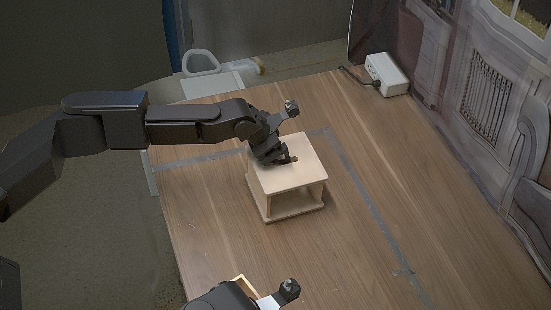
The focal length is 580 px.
How far away does the white power outlet box near (382, 62) sit from the point where this was shot (m)? Leave out the unit.
1.65
What depth does the camera see the spot at (1, 231) at (m)? Leave out the unit.
2.31
Which object has the greater depth, the spot at (168, 308) or the spot at (380, 284)?
spot at (168, 308)
Does the spot at (229, 131) sit beyond the 0.8 m mark from the camera? Return a boolean.
true
For this image, determine the depth of the spot at (187, 135). [m] Leave out the unit.
1.18
Estimate how far from the lens the spot at (211, 128) is. [m] Leave out the unit.
1.16
Depth estimate for the spot at (485, 240), please. [m] Leave out the unit.
1.32
